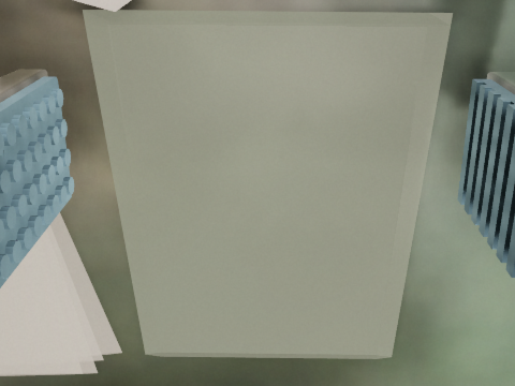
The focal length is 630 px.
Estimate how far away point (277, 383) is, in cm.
17.1
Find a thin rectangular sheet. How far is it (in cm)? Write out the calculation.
Pixel: (264, 133)
Edge pixels: (113, 183), (422, 185)
Span in pixels = √((422 - 113)² + (185 - 183)²) = 309 px
True span ≈ 6.3 cm
Distance from the camera = focal length · true span / span in pixels = 630 · 6.3 / 309 = 12.8 cm
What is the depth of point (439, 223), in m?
0.137
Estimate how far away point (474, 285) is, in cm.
14.8
